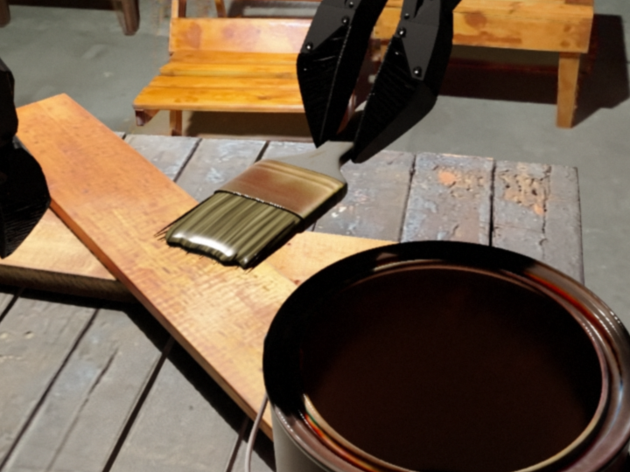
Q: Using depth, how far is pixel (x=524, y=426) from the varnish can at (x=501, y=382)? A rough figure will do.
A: approximately 3 centimeters
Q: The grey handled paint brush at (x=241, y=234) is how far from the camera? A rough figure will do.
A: approximately 40 centimeters
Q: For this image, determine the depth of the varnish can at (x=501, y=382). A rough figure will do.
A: approximately 52 centimeters
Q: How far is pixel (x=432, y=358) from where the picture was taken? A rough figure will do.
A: approximately 53 centimeters
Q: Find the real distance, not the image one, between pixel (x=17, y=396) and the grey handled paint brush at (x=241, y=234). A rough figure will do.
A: approximately 35 centimeters
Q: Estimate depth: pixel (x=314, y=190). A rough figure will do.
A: approximately 43 centimeters
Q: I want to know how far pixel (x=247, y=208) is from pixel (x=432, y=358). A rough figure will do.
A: approximately 17 centimeters
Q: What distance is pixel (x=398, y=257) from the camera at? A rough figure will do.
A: approximately 47 centimeters
